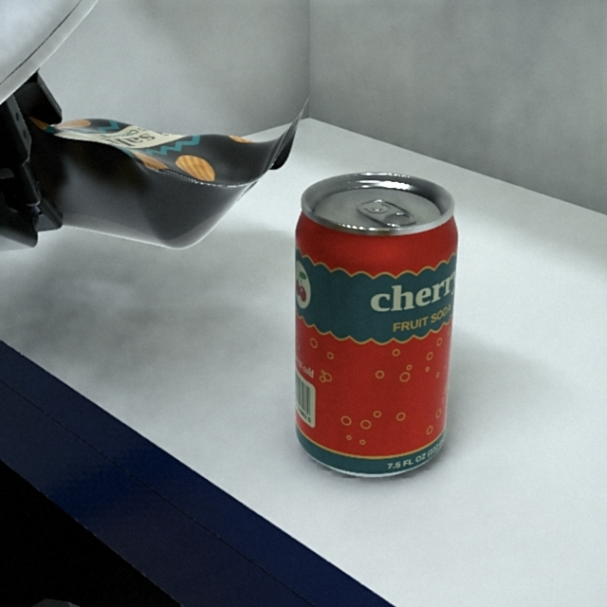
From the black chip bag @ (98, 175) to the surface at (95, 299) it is 9.0cm.
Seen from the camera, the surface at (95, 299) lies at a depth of 56.3cm.
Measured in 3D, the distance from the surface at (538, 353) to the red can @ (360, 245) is 16.0cm.
